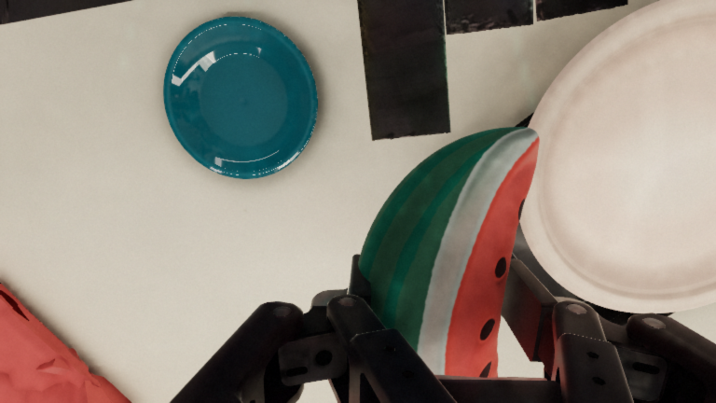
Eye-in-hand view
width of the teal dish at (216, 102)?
approx. 9.8 cm
